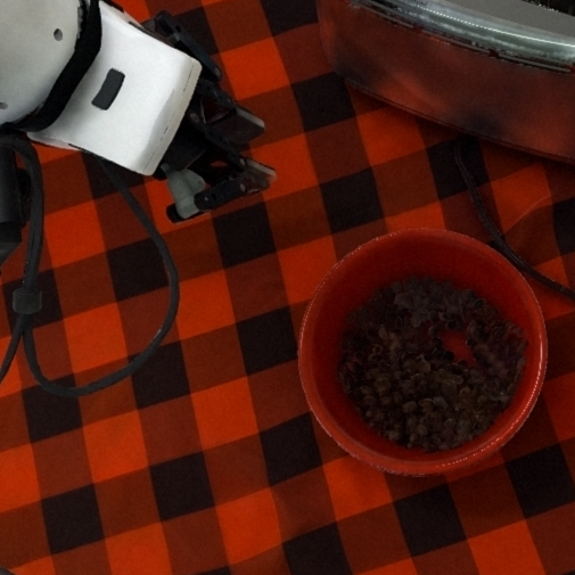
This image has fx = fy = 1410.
The point at (175, 165) or the point at (348, 550): which one is nearer the camera?
Answer: the point at (175, 165)
How far are the point at (178, 148) and the red bowl near (511, 303) from each other, in cm? Roughly is fine. Spell it out.
Answer: twenty-six centimetres
In terms of distance from the camera, does the point at (244, 67) exceed the point at (74, 2)? (yes/no)
Answer: yes
Please estimate how far the point at (247, 49) lies from the point at (348, 550). Answer in cm. Roughly is fine. Spell it out.
Answer: thirty-seven centimetres
How far is the point at (407, 535) from me, looking through this camera, in cm? Roughly is fine. Spell it out.
Answer: ninety-four centimetres
Camera distance of the red bowl near (511, 303), in cm? Roughly is fine. Spell it out.
Answer: ninety-two centimetres
Do you think the point at (178, 148) or the point at (247, 49) is closer to the camera?
Answer: the point at (178, 148)
